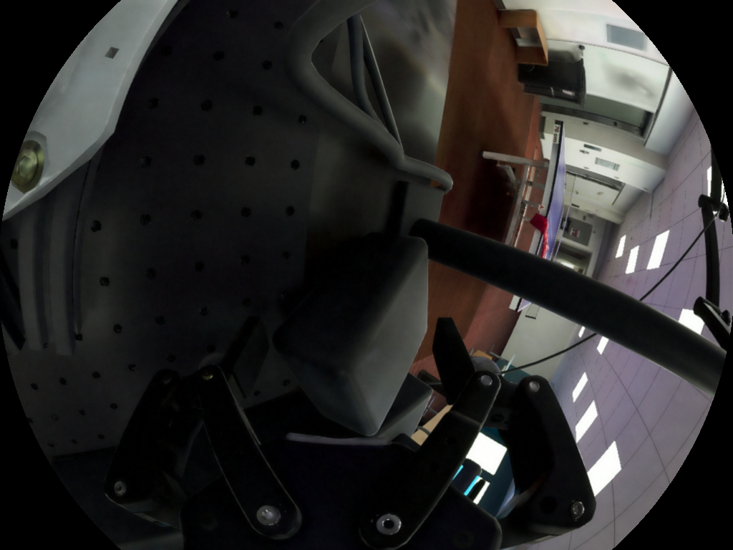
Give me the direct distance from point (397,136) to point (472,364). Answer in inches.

approximately 5.7 inches

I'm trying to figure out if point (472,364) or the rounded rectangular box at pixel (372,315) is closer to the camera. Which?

point (472,364)

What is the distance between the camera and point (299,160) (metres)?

approximately 0.123 metres

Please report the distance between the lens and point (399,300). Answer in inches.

approximately 5.4 inches

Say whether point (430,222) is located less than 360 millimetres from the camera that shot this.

yes

